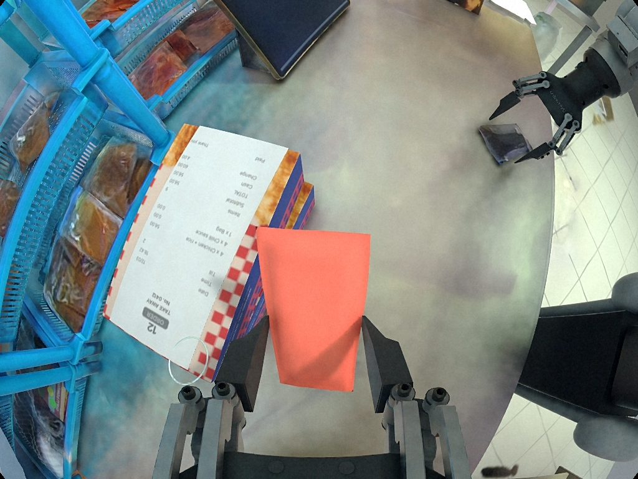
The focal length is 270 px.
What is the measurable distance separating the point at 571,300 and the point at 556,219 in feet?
1.583

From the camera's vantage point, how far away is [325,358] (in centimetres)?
14.8

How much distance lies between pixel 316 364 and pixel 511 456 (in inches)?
67.04

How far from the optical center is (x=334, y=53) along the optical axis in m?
0.348

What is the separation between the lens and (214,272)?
0.176m

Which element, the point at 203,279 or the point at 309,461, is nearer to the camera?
the point at 309,461

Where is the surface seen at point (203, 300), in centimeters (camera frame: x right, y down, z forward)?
(-7.9, 4.2, 17.2)

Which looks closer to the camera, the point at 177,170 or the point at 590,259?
the point at 177,170

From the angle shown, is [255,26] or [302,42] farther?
[302,42]

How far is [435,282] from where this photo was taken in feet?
0.918

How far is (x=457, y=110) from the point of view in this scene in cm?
32.8

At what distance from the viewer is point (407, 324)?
27.1 cm

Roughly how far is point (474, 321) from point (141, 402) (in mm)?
418

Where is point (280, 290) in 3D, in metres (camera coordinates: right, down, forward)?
(-0.021, 0.028, 0.146)

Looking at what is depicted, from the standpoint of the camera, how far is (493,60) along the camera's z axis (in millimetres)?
359

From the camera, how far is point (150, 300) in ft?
0.563

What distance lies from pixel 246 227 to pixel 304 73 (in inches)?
10.99
